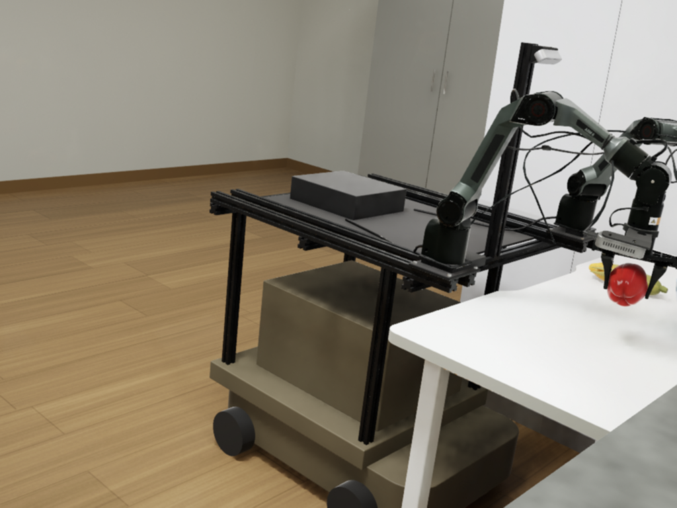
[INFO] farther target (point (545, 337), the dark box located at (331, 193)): The dark box located at (331, 193).
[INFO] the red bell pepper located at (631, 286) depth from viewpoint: 1.5 m.
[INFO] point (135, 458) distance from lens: 2.3 m.
